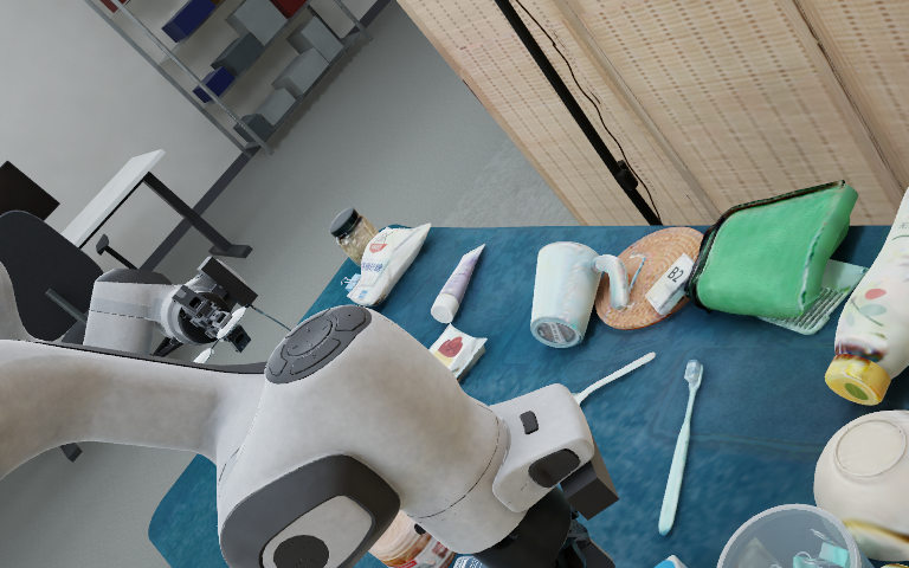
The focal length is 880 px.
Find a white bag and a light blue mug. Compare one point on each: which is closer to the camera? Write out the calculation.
White bag: at (404, 247), depth ≈ 149.3 cm
Light blue mug: at (561, 316), depth ≈ 100.4 cm
Comparison: 100.4 < 149.3
Closer to the camera: light blue mug
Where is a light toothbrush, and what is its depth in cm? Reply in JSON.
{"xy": [669, 515], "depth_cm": 77.0}
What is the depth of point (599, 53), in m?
1.820
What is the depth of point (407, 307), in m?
1.409
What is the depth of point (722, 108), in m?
1.712
